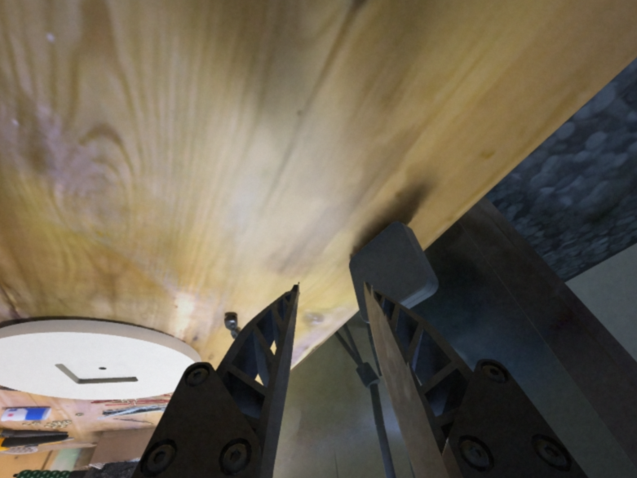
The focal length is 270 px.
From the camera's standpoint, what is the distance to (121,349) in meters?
0.265

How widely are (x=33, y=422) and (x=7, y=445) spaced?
0.119 metres

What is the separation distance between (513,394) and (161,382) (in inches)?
15.79

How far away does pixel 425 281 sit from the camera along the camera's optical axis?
155mm

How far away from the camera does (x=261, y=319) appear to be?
0.318 feet

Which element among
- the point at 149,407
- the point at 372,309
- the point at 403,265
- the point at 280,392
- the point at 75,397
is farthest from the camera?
the point at 149,407

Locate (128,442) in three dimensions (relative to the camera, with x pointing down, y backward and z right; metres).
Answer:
(0.400, -0.525, -0.370)

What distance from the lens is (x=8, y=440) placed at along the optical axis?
480mm

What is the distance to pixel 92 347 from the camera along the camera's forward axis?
0.254 m

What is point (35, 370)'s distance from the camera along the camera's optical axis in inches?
10.89

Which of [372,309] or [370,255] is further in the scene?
[370,255]

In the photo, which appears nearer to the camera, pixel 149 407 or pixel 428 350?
pixel 428 350

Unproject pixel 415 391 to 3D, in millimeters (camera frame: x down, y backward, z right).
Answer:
(40, -70, 26)

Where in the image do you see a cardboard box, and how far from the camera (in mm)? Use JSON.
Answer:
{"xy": [130, 444], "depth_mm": 524}

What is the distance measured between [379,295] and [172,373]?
321mm

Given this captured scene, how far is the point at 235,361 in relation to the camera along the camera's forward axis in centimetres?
8.1

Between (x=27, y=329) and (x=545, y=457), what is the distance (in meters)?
0.344

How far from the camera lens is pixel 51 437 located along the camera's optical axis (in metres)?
0.496
